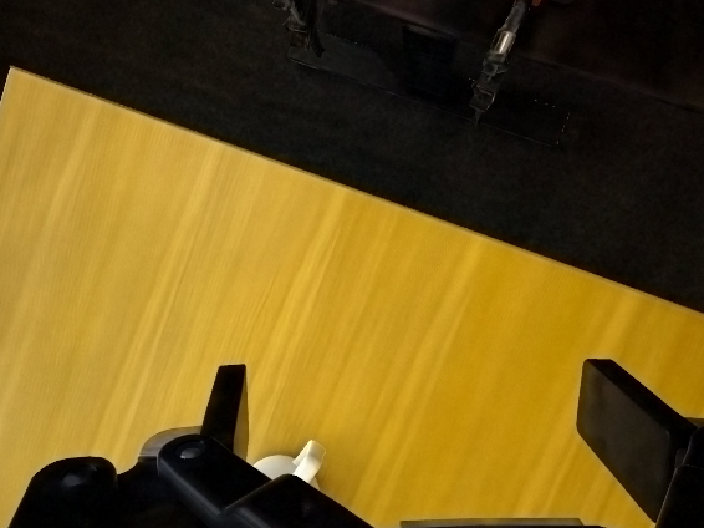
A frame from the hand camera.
depth of point (60,118)	59 centimetres.
camera range to point (44,153)	59 centimetres.
est. distance point (515,478) to point (617,178)	87 centimetres.
depth offset point (617,178) relative to point (350,330)	67 centimetres.
point (515,478) depth from viewpoint	57 centimetres.
less depth (point (684,196) vs point (45,82))	Point (45,82).
